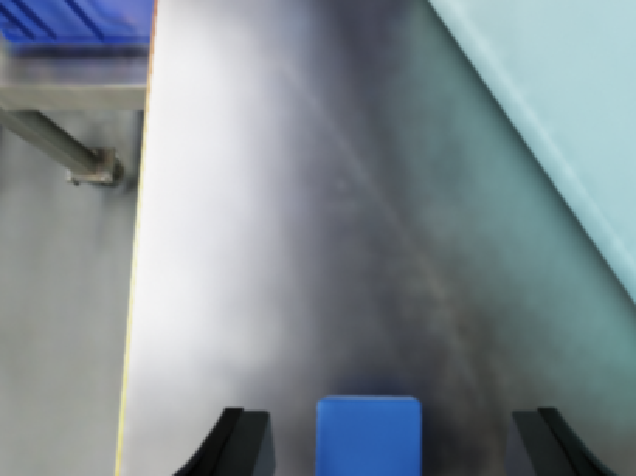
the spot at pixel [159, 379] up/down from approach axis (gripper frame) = down by 1.5 centimeters
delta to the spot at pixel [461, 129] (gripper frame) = right by 3.3 centimeters, up by 7.2 centimeters and forward by 10.1 centimeters
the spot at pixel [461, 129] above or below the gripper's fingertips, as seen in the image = above
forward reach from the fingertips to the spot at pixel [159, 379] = 4.2 centimeters
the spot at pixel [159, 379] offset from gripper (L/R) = left by 9.0 centimeters
